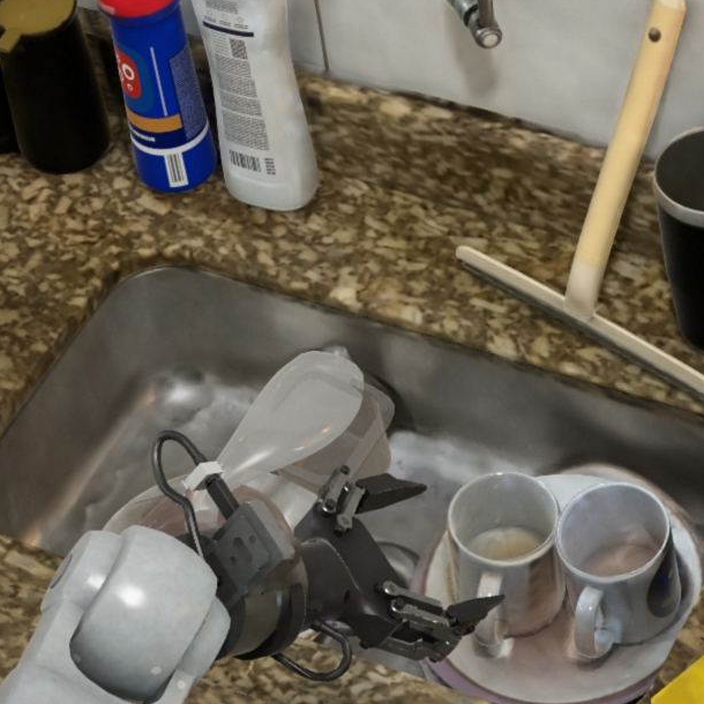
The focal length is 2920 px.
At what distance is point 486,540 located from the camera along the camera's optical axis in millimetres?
2211

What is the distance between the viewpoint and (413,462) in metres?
2.34

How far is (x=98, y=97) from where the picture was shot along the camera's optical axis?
2.37m

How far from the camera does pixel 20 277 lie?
2317 millimetres

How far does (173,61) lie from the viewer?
2268mm

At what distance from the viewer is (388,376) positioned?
2.30 metres

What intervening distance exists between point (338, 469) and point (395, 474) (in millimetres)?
530

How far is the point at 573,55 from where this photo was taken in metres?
2.17

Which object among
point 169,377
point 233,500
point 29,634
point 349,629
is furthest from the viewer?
point 169,377

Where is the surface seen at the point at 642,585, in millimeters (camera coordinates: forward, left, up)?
(2108, -210, -169)

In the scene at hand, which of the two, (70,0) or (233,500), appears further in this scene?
(70,0)

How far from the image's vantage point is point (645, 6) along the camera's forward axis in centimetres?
210.3

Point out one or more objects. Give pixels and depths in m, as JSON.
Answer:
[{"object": "blue bottle", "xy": [174, 141], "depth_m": 2.318}, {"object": "white bottle", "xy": [256, 53], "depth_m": 2.210}, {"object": "cream squeegee", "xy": [609, 208], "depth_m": 2.132}, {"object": "white mug", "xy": [622, 538], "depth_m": 2.198}, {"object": "silver tap lever", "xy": [484, 21], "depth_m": 2.079}]

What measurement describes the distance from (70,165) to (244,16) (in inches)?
10.58

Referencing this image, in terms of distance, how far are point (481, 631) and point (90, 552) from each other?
0.58 metres

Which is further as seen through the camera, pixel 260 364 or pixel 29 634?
pixel 260 364

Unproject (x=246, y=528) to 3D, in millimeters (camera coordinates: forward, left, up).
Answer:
(1639, 59, -99)

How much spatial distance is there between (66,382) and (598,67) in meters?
0.49
